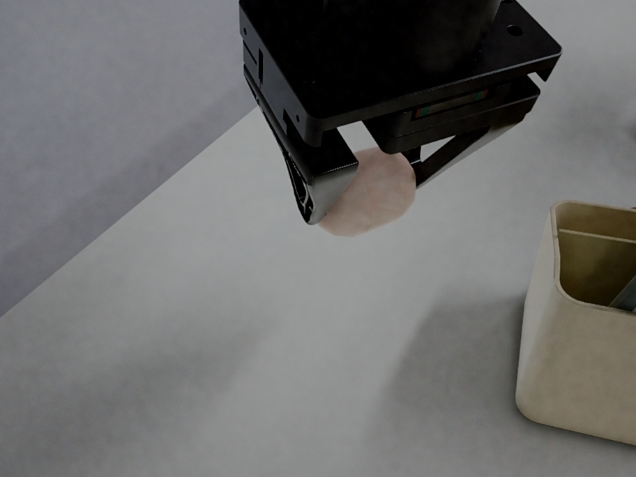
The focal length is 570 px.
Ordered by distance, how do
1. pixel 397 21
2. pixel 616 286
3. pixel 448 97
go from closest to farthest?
pixel 397 21
pixel 448 97
pixel 616 286

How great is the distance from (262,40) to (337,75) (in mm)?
28

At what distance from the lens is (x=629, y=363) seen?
0.265 m

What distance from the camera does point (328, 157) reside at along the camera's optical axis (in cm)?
20.1

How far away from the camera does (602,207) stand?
328 millimetres

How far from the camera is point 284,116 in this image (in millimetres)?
194

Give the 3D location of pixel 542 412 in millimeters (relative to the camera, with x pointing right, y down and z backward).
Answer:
(125, 97, -315)

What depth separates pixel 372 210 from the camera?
26.3 cm

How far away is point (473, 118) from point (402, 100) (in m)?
0.039

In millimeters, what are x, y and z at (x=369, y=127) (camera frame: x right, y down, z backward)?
(19, -40, -206)

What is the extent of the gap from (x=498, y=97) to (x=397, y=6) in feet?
0.192

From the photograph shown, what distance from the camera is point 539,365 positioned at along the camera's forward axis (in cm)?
29.3

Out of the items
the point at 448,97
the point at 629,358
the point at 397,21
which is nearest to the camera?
the point at 397,21

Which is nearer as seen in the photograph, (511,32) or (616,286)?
(511,32)

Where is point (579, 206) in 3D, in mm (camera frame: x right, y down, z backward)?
(153, -19, -332)

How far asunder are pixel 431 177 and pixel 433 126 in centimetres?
7.2

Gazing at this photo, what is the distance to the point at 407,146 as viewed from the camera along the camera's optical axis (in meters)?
0.203

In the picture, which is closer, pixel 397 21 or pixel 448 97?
pixel 397 21

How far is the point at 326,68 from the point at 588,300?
213mm

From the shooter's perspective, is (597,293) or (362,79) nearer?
(362,79)

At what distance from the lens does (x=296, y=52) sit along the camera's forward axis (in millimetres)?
188

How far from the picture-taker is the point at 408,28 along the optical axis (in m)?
0.170

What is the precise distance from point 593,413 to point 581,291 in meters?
0.065
